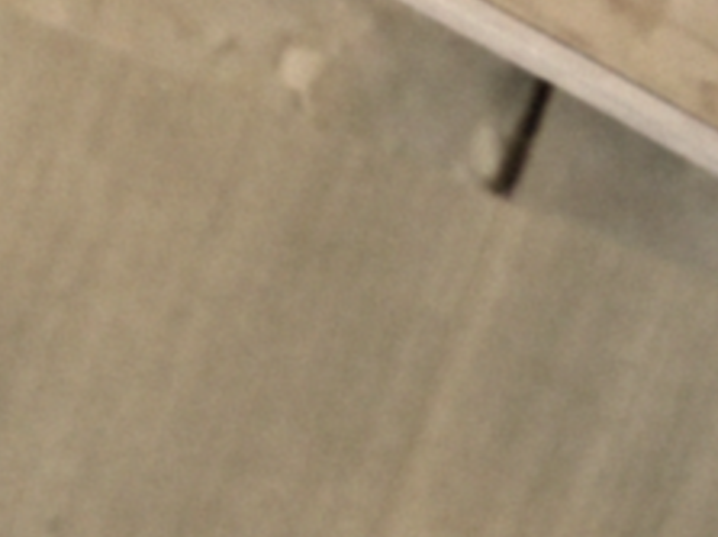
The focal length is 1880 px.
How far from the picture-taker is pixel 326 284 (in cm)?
35.3

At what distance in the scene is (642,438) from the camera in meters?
0.373

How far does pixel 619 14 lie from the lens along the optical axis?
12.33 inches

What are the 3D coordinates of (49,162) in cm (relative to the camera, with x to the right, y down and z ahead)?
(-5.5, -1.9, 33.8)

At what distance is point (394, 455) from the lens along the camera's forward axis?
36.0 cm

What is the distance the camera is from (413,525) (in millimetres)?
362

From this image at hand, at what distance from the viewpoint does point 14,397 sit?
1.118 feet

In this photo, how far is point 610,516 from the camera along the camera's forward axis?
14.67 inches

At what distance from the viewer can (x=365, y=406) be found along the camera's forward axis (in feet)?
1.173

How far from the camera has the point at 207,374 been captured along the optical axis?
1.146 feet
